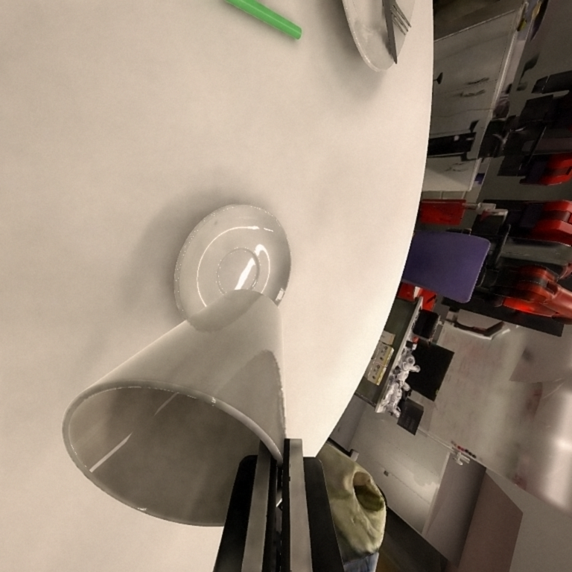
Input: Please determine how far apart the purple chair at 450,261 and the white mug at 193,380 are. Measure in millimetres.
Output: Approx. 1824 millimeters
Input: What's the distance to the white mug at 193,380 from the camera position, in millimetres?
Output: Approx. 66 millimeters
Input: closer one? the green straw at 253,10 / the dark grey knife at 392,45
Output: The green straw
Input: The dark grey knife at 392,45 to the green straw at 253,10, how far, in millimetres?
Output: Approx. 244 millimeters
Input: Camera distance of the point at 276,19, in millimetres?
Output: Approx. 180 millimeters
Input: How far does the point at 144,505 lie from the point of view of this shot, in millimetres?
Output: Approx. 94 millimeters
Input: Estimate how far from the lens the purple chair at 450,261 is. Measure in millimetres.
Output: Approx. 1437 millimeters
